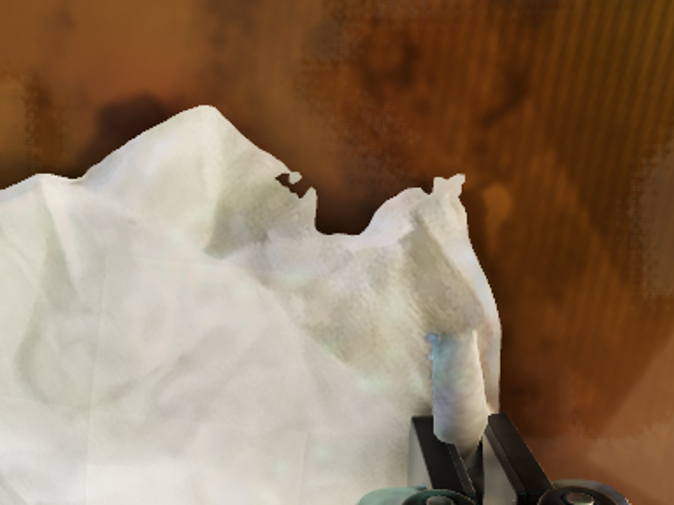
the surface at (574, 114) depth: 15.7 centimetres
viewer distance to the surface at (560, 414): 16.8 centimetres
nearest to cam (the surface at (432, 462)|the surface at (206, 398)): the surface at (432, 462)
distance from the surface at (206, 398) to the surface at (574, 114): 9.0 centimetres
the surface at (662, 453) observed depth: 16.7 centimetres
